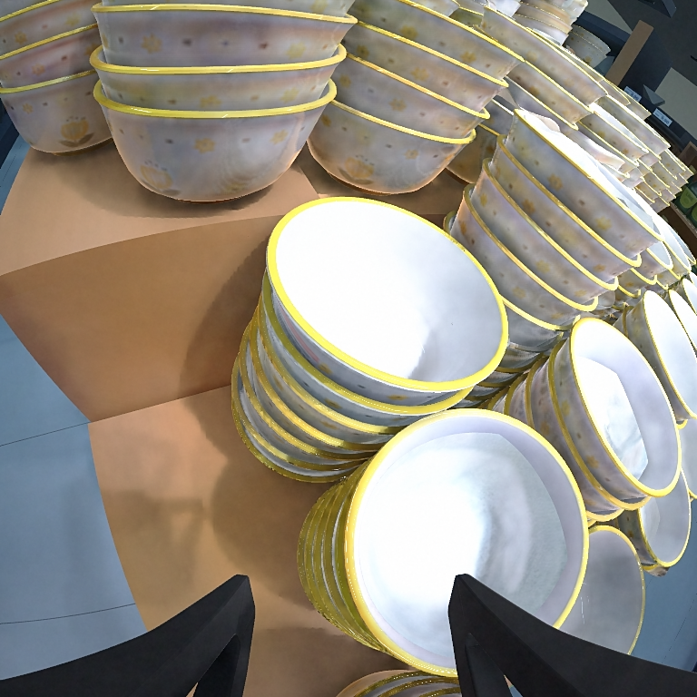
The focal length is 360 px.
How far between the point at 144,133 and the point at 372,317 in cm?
15.8

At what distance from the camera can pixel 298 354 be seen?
0.457 feet

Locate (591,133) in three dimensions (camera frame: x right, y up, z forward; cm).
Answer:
(22.4, 19.8, 23.4)

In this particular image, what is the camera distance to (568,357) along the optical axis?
6.39 inches

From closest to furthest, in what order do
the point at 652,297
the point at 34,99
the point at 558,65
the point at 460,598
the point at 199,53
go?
the point at 460,598 < the point at 199,53 < the point at 34,99 < the point at 558,65 < the point at 652,297

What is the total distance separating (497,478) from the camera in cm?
17.5

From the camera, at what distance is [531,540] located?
0.152 meters

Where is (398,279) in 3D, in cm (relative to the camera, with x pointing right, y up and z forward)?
(3.1, 4.3, 21.7)

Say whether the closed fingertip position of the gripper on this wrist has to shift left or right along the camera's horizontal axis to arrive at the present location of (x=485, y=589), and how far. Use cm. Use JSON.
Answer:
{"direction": "right", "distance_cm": 2.7}

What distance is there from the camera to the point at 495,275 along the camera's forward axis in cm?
18.9

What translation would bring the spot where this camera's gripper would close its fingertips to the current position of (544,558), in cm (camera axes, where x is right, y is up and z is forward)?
(9.7, -4.6, 6.9)

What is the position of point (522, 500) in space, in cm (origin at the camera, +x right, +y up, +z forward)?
(9.4, -8.2, 16.5)

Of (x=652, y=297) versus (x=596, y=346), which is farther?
(x=652, y=297)

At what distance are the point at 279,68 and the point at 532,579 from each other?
9.70 inches

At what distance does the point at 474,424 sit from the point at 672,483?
0.135m

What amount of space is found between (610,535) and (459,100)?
298 millimetres

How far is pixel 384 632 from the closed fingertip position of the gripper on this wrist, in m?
0.053

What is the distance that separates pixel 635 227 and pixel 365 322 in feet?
0.530

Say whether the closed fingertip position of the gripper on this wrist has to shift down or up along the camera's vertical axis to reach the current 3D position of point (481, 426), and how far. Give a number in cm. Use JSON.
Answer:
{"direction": "up", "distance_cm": 2.2}

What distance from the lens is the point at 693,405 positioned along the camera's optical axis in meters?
0.207

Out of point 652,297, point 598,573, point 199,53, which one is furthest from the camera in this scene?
point 652,297

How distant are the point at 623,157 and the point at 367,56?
0.271 meters

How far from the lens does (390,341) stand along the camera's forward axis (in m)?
0.209

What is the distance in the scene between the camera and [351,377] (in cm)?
13.0

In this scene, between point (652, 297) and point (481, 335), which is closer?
point (481, 335)

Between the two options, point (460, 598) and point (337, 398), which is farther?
point (337, 398)

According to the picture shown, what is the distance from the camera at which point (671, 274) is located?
0.863 feet
